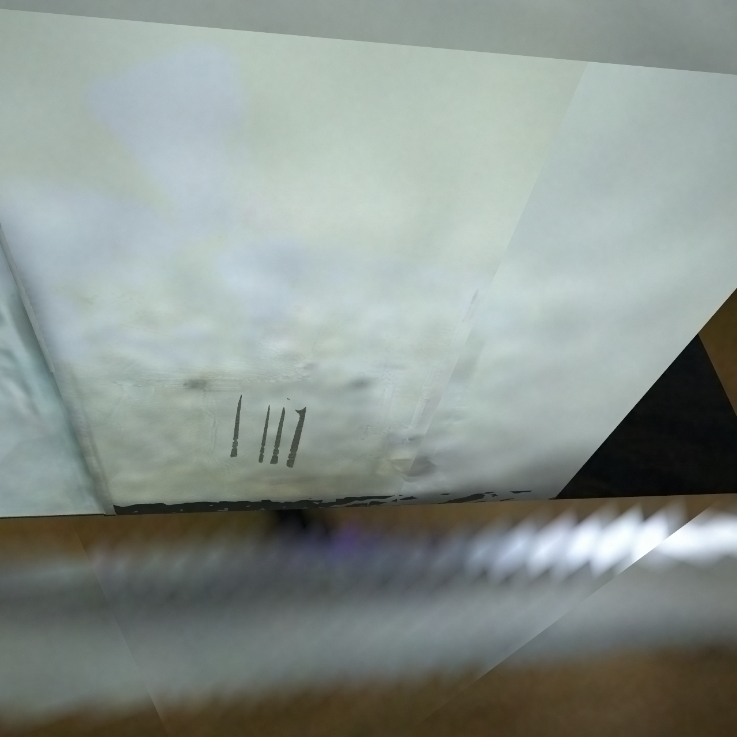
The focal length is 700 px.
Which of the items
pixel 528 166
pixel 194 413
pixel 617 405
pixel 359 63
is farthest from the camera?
pixel 617 405

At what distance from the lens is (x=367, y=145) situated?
67.81 inches

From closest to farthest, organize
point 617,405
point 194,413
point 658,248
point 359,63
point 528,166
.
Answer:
point 359,63, point 528,166, point 658,248, point 194,413, point 617,405

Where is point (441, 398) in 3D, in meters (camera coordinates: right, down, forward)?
(0.289, 0.117, 2.745)

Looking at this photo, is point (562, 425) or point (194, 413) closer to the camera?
point (194, 413)

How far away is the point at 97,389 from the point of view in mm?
2454

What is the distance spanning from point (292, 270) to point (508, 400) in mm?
1169

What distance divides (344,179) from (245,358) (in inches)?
32.71

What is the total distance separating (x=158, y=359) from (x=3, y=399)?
596mm

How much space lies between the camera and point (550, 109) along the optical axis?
1692 mm

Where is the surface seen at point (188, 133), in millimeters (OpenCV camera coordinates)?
(-424, -553, 1643)

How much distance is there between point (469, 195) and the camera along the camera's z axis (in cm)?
189.2

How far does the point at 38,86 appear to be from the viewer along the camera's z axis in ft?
4.95

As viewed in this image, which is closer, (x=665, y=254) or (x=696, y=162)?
(x=696, y=162)

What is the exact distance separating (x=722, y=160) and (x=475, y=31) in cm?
79.7

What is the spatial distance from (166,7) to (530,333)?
1.54 metres

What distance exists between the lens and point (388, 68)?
1.56 metres

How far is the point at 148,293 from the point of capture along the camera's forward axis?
6.814 feet

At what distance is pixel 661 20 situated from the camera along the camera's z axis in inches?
69.69

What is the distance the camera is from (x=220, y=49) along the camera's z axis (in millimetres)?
1481

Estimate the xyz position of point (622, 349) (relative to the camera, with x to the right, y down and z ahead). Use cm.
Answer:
(94.4, -7.0, 259.5)

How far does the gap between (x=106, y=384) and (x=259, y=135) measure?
1.19m

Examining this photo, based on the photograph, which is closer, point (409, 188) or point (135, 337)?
point (409, 188)
